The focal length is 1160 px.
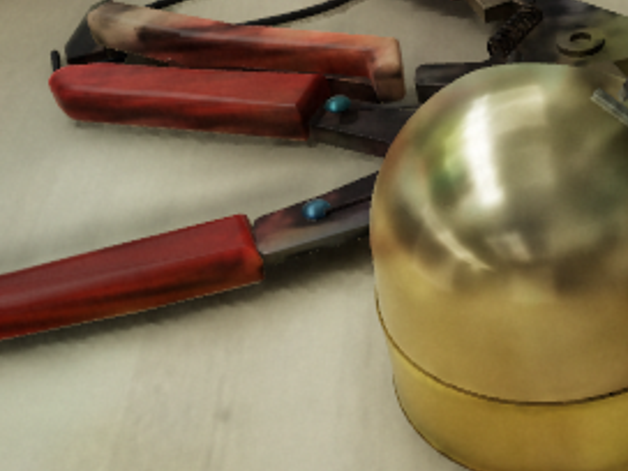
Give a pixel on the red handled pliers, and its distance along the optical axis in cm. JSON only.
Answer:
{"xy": [204, 271], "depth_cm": 26.2}

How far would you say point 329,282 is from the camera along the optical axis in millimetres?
266

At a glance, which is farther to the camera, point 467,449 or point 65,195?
point 65,195

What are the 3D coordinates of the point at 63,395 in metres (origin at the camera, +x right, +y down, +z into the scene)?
(-0.054, 0.035, 0.255)

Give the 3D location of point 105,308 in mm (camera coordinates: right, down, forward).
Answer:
(-47, 16, 264)

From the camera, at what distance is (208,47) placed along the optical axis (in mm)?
329

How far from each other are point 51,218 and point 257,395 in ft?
0.31

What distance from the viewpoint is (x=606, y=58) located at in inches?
11.76

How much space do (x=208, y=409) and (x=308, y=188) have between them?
0.245 ft

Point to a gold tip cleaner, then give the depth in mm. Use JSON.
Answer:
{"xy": [580, 370], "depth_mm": 190}

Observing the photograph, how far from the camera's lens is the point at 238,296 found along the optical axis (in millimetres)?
268

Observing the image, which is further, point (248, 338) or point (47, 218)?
point (47, 218)

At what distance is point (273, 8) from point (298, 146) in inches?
3.24

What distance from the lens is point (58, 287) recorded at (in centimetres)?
26.4

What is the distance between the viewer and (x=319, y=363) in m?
0.25

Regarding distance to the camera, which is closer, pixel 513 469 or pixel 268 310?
pixel 513 469

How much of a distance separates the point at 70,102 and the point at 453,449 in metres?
0.17

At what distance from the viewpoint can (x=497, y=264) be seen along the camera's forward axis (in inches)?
7.25

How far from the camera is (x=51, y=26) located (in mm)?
396
